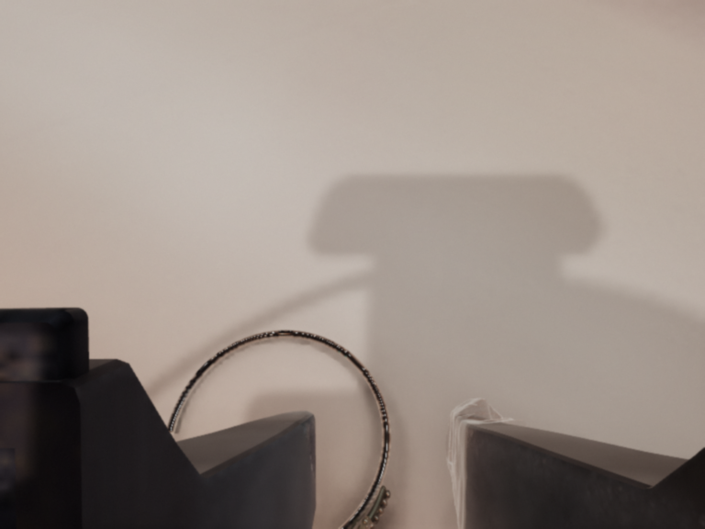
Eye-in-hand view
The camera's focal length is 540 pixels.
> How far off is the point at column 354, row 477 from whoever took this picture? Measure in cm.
Looks like 12.8 cm.
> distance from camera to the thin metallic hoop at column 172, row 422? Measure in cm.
It's roughly 13.0 cm from the lens.
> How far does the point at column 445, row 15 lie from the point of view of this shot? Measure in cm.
Its depth is about 19.8 cm.
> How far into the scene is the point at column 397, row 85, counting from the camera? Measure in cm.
18.3 cm or so.
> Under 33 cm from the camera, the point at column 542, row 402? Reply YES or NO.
YES
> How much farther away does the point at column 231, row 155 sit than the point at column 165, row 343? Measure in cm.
Around 2.8 cm deeper.
